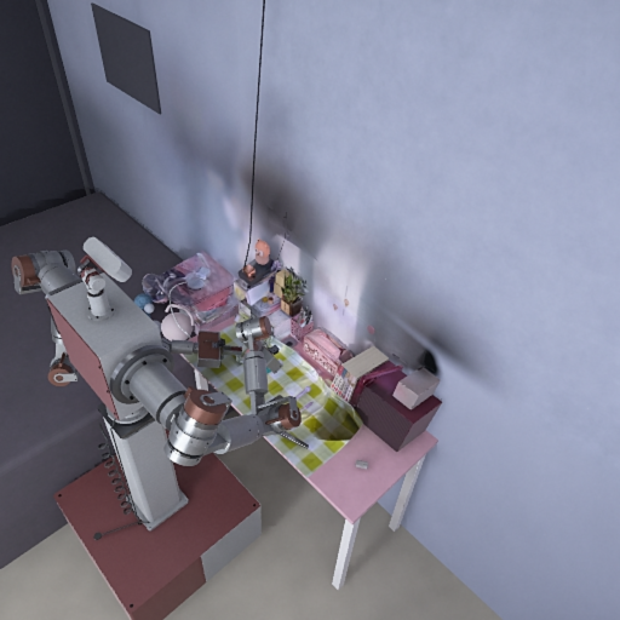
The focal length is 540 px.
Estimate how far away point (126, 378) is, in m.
1.322
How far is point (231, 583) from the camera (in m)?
2.196
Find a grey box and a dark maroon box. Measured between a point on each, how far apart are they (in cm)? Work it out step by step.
Grey box: pixel (419, 383), depth ≈ 173.9 cm
Dark maroon box: pixel (379, 413), depth ≈ 184.0 cm
Difference in the image plane ≈ 16.5 cm
Depth difference = 184.0 - 173.9 = 10.1 cm
Distance = sqrt(difference in the image plane^2 + depth difference^2) = sqrt(16.5^2 + 10.1^2) = 19.3 cm
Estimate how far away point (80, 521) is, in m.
2.029
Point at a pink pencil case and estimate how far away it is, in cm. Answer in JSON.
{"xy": [323, 351], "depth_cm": 208.3}
